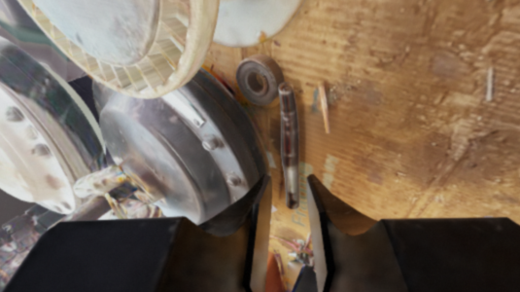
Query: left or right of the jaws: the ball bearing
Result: left
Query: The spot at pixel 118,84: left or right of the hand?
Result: left
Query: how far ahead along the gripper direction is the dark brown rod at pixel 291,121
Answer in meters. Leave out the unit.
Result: 0.043
